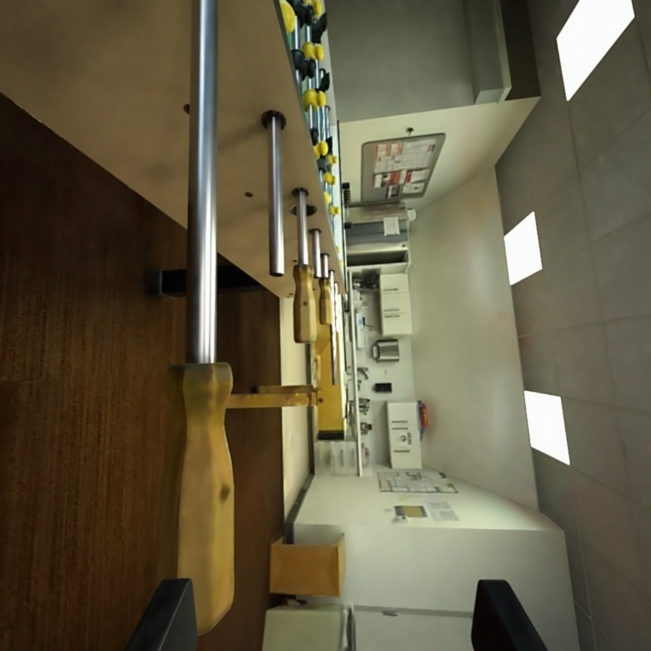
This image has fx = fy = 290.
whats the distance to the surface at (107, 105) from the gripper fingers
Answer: 44.7 cm
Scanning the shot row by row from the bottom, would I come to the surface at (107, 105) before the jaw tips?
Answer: no
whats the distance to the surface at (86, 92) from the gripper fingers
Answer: 44.5 cm
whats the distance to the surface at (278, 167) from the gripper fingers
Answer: 35.0 cm
